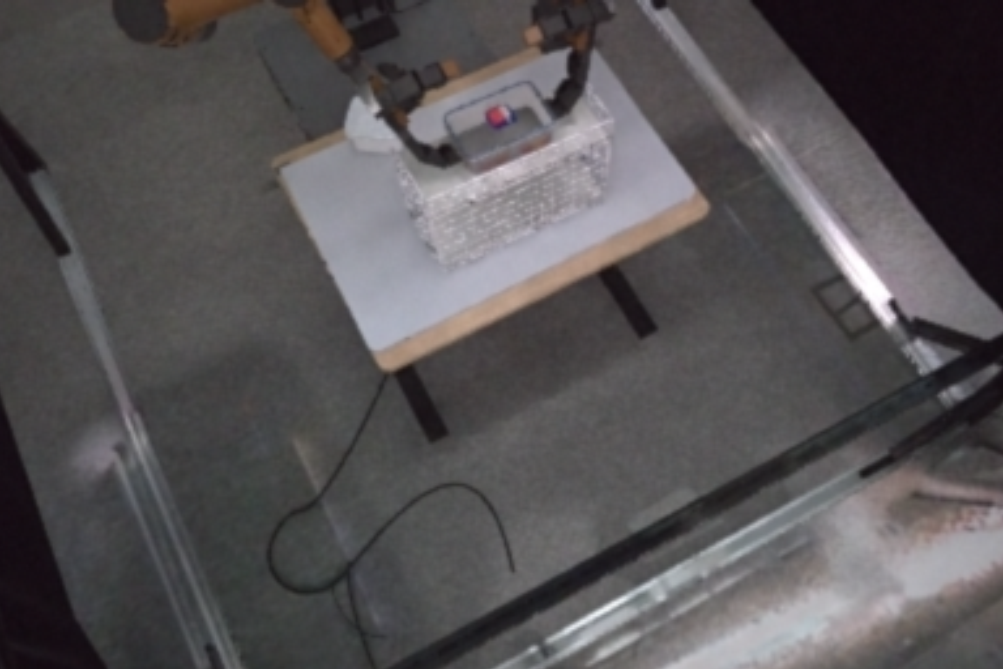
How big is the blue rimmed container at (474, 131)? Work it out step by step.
Real size ≈ 20.2 cm
Edges: (449, 145), (547, 104)
Size in the image = √((547 − 449)² + (145 − 104)²) = 106 px
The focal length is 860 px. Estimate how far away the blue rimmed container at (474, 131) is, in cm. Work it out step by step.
Depth = focal length × real size / size in the image = 860 × 20.2 / 106 = 163.9 cm
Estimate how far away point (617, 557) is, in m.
1.416
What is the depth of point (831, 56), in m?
2.672
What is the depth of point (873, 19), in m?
2.397
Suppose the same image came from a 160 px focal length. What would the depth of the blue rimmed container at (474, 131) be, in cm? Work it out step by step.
Depth = focal length × real size / size in the image = 160 × 20.2 / 106 = 30.5 cm
